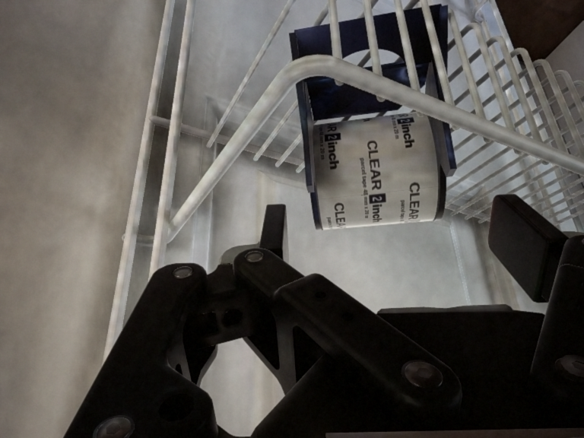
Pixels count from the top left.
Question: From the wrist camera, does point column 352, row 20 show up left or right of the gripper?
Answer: The answer is left.

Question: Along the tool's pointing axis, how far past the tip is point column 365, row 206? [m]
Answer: That'd be 0.015 meters.

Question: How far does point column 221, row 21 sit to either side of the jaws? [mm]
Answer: Roughly 81 millimeters to the left.

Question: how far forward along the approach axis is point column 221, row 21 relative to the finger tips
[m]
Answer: About 0.150 meters, forward only.

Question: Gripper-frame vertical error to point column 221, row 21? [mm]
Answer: The gripper should go 64 millimeters up.

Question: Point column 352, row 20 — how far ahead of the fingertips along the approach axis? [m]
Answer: 0.017 meters ahead.

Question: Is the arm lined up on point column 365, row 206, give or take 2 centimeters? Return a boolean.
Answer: True

